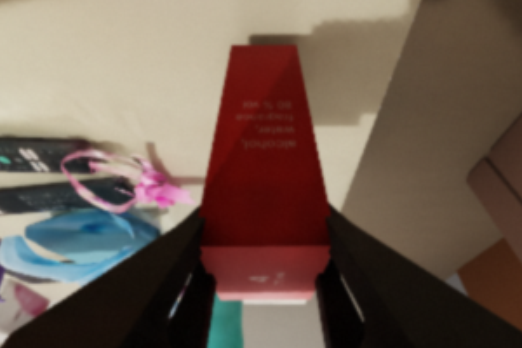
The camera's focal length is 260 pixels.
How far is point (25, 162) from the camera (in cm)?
26.8
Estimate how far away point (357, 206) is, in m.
1.748
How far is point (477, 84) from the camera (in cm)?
108.3
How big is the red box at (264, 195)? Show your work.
Actual size ≈ 13.9 cm
Edges: (264, 45), (264, 298)
Size in pixels = 298 - 45 = 253 px
